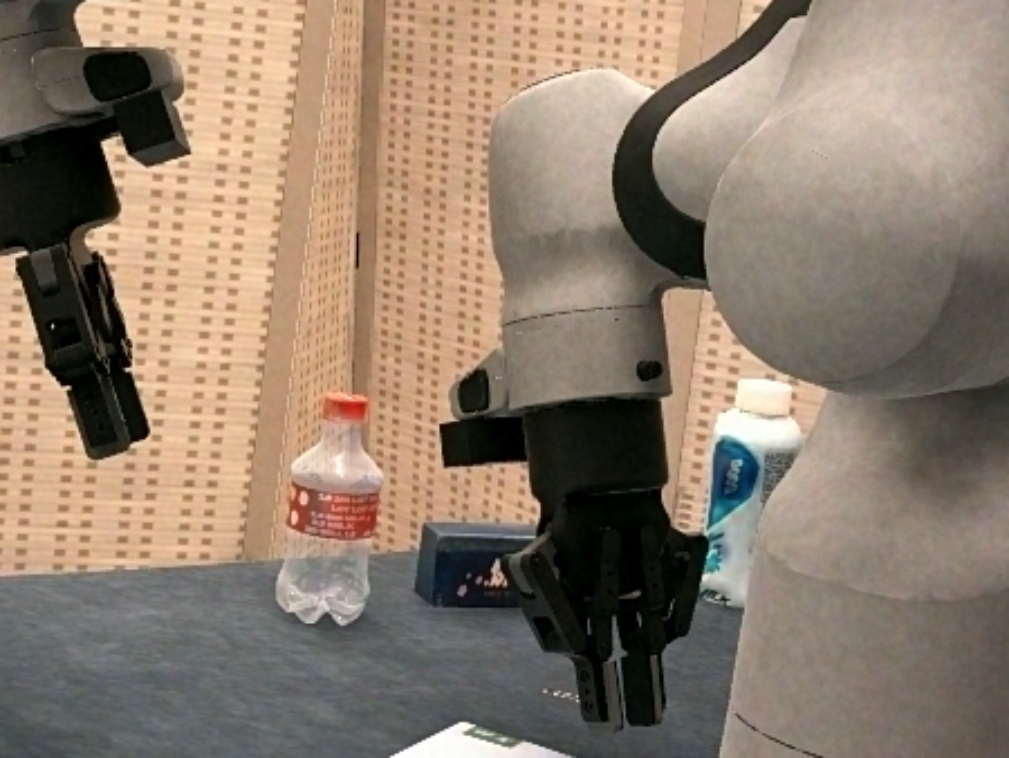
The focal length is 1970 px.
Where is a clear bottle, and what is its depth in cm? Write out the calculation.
Position in the image: (332, 584)
Edges: (319, 618), (342, 423)
Apparent size = sqrt((342 - 319)^2 + (618 - 423)^2) = 196 px
Physical size: about 13.1 cm
Distance from the camera = focal length * physical size / apparent size = 1970 * 13.1 / 196 = 131.7 cm
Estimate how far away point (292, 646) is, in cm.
127.3
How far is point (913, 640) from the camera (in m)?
0.717
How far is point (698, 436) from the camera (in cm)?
203.6
